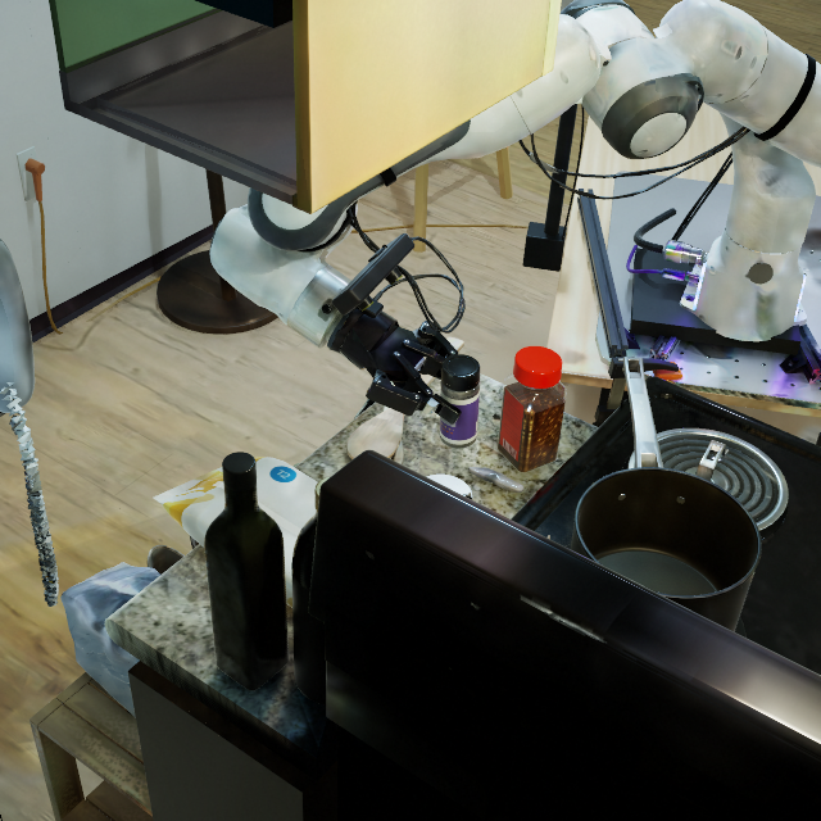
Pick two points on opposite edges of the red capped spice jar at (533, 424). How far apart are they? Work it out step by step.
Actual span ≈ 7.2 cm
Endpoints: (500, 420), (560, 429)
Apparent span = √((560 − 500)² + (429 − 420)²) = 61 px
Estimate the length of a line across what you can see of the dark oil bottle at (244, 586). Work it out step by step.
Actual span ≈ 7.2 cm
Endpoints: (209, 588), (285, 585)
Apparent span = √((285 − 209)² + (588 − 585)²) = 76 px
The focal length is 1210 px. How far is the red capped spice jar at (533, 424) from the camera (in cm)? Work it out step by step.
Depth = focal length × actual span / apparent span = 1210 × 7.2 / 61 = 142.8 cm
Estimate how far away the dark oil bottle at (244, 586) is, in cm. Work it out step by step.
Depth = focal length × actual span / apparent span = 1210 × 7.2 / 76 = 114.6 cm
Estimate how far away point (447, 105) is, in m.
0.851
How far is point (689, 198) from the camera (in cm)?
216.3
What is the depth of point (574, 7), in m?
1.394
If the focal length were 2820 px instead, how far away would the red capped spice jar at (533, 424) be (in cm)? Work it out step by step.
Depth = focal length × actual span / apparent span = 2820 × 7.2 / 61 = 332.9 cm
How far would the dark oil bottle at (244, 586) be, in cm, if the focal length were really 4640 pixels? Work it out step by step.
Depth = focal length × actual span / apparent span = 4640 × 7.2 / 76 = 439.6 cm
